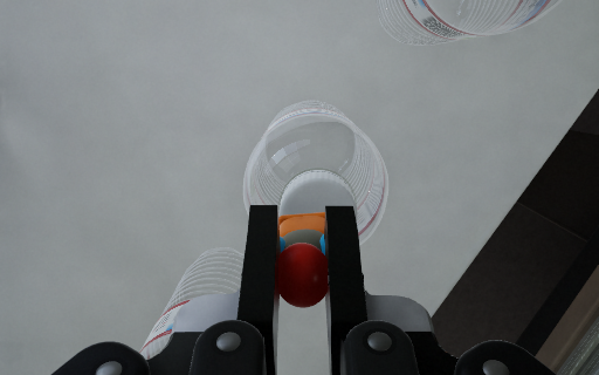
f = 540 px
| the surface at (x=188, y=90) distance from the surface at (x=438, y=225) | 20.1cm. |
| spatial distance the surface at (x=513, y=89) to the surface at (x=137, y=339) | 32.7cm. |
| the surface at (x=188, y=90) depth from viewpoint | 37.2cm. |
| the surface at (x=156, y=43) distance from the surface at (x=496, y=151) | 24.6cm. |
